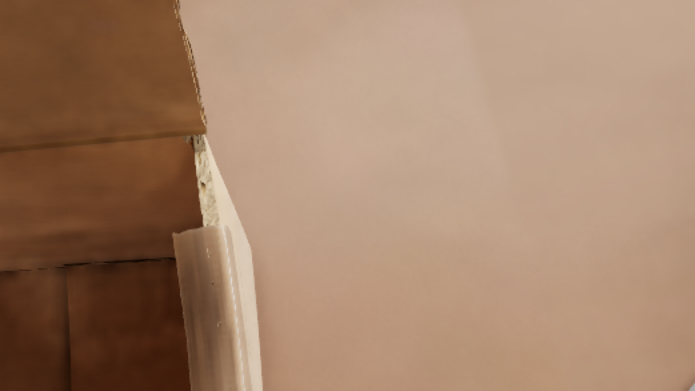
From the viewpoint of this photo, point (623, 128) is 36.0 centimetres away.
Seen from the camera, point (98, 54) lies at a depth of 9.5 centimetres.
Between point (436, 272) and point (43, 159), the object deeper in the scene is point (436, 272).
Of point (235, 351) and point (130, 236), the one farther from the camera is point (130, 236).
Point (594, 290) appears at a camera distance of 33.1 centimetres.
